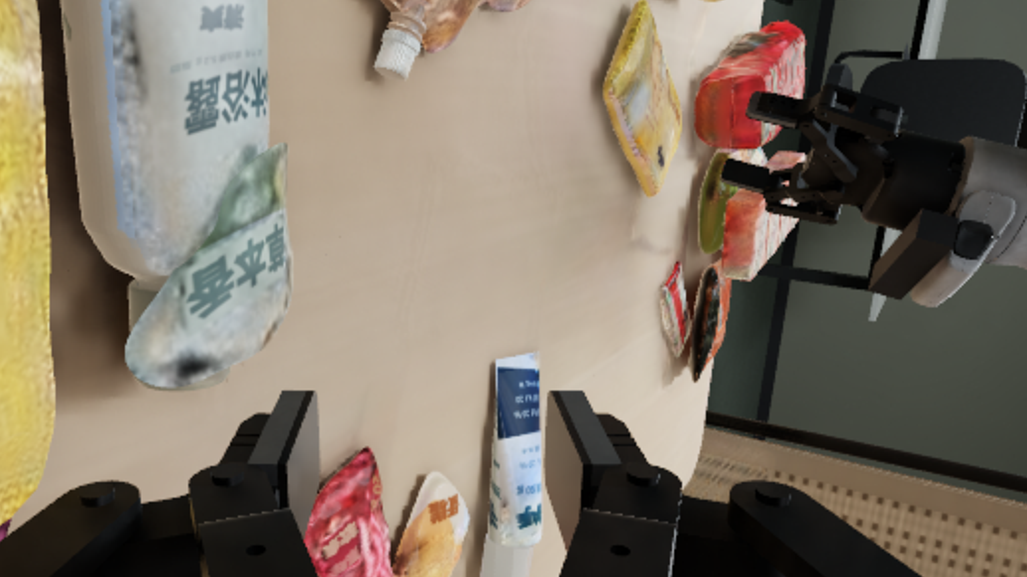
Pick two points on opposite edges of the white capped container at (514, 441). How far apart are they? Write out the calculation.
True size ≈ 13.0 cm
Opposite edges: (514, 357), (514, 547)
Apparent size = 547 - 357 = 190 px
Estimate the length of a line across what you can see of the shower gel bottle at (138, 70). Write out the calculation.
True size ≈ 6.3 cm
Opposite edges: (67, 75), (267, 62)
Apparent size = sqrt((267 - 67)^2 + (75 - 62)^2) = 200 px
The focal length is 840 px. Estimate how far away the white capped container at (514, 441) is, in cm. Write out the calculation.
Distance from the camera = focal length * true size / apparent size = 840 * 13.0 / 190 = 57.5 cm
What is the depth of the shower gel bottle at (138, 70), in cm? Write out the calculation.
Distance from the camera = focal length * true size / apparent size = 840 * 6.3 / 200 = 26.5 cm
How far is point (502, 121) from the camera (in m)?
0.514
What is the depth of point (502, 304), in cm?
55.9
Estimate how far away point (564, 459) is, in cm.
15.6
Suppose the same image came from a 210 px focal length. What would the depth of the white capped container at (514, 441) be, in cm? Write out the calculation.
Distance from the camera = focal length * true size / apparent size = 210 * 13.0 / 190 = 14.4 cm
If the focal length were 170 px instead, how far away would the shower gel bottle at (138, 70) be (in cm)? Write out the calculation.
Distance from the camera = focal length * true size / apparent size = 170 * 6.3 / 200 = 5.4 cm
